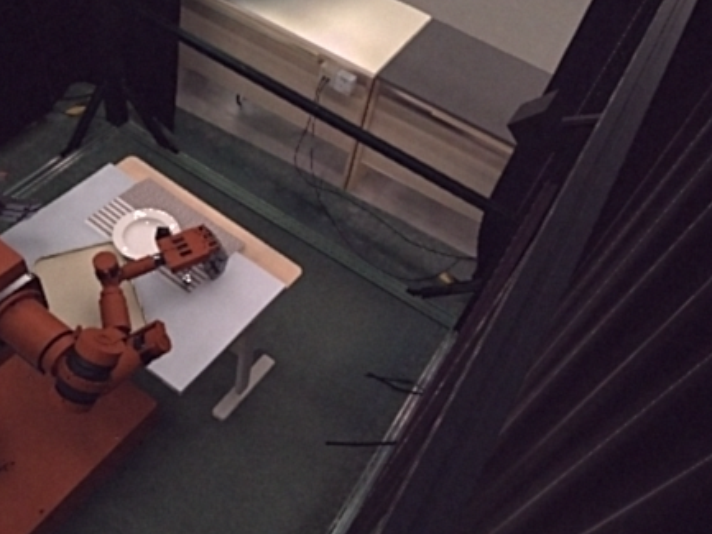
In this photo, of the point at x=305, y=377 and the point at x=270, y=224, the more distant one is the point at x=270, y=224.
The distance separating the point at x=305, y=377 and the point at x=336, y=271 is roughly 0.6 m.
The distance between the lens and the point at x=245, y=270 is 2.1 m.
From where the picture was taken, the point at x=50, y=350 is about 1.3 m away.
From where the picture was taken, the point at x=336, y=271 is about 3.0 m away.
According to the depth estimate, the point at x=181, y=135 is 3.4 m from the camera.
